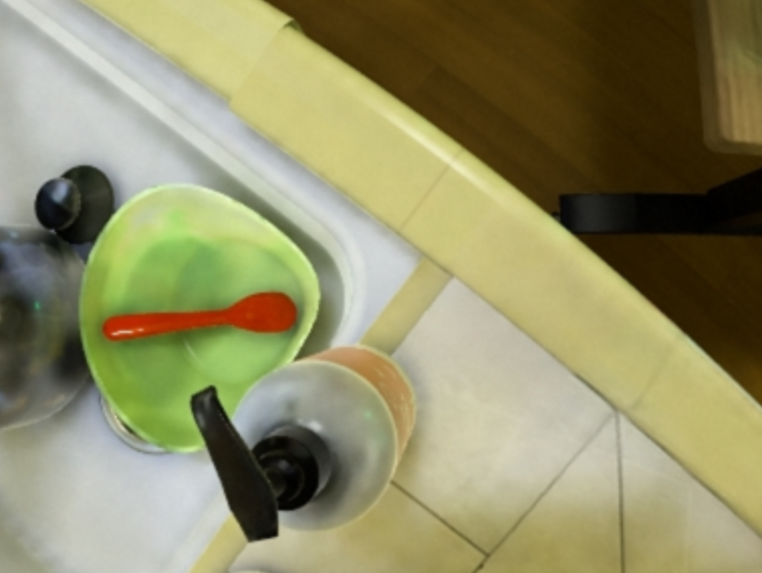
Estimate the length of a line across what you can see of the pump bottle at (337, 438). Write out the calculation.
Actual size ≈ 6.1 cm
Edge pixels: (302, 359), (370, 510)
Apparent size = √((370 − 302)² + (510 − 359)²) = 166 px
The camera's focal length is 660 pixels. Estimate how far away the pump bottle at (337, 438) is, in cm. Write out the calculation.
Distance from the camera = focal length × actual size / apparent size = 660 × 6.1 / 166 = 24.3 cm
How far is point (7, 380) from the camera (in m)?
0.443
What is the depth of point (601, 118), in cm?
119.6
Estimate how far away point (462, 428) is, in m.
0.356
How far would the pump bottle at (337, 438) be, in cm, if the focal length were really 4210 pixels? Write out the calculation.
Distance from the camera = focal length × actual size / apparent size = 4210 × 6.1 / 166 = 154.7 cm
